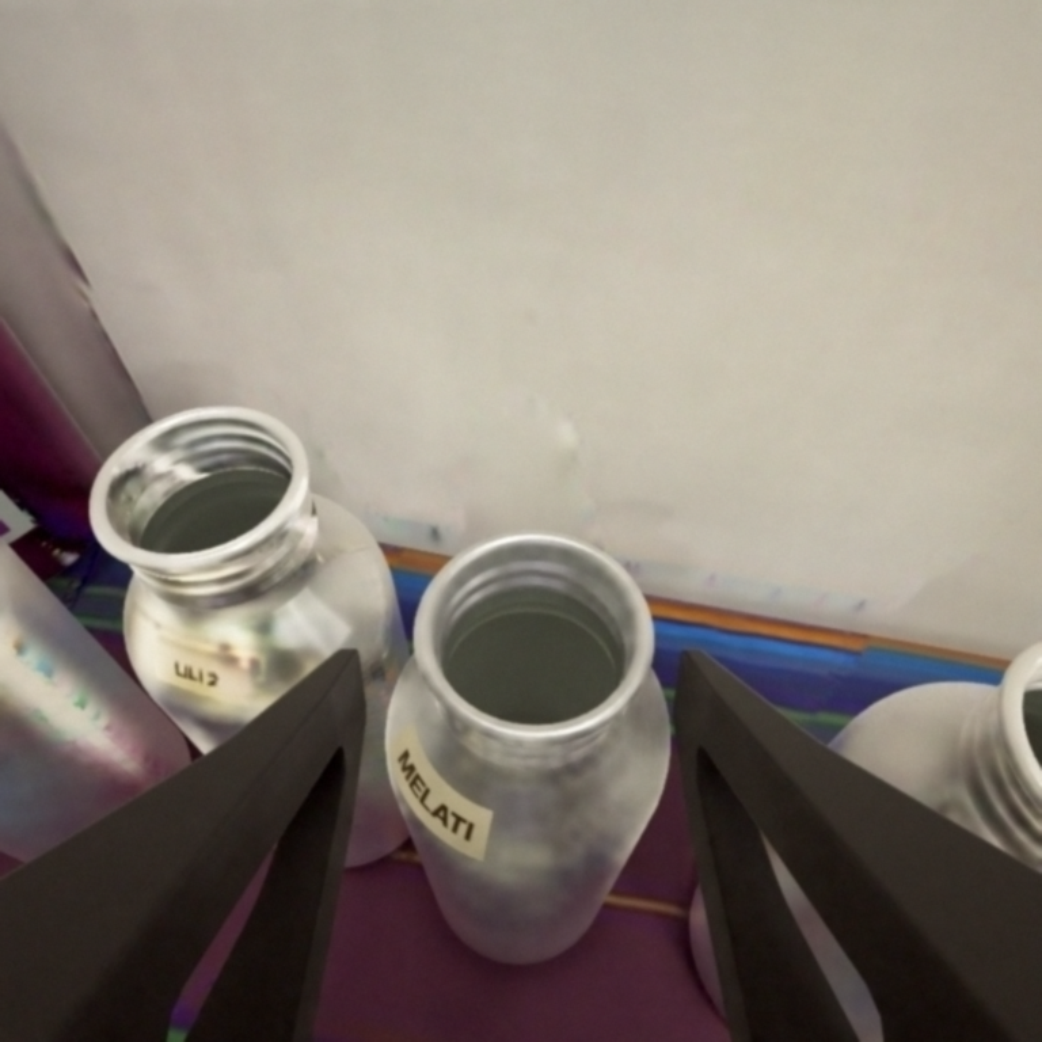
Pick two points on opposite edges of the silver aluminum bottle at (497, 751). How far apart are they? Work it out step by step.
Real span ≈ 4.9 cm
Edge pixels: (388, 771), (668, 722)
Span in the image = √((668 - 388)² + (771 - 722)²) = 284 px
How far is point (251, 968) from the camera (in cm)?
8.7
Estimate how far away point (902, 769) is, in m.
0.117
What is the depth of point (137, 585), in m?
0.134
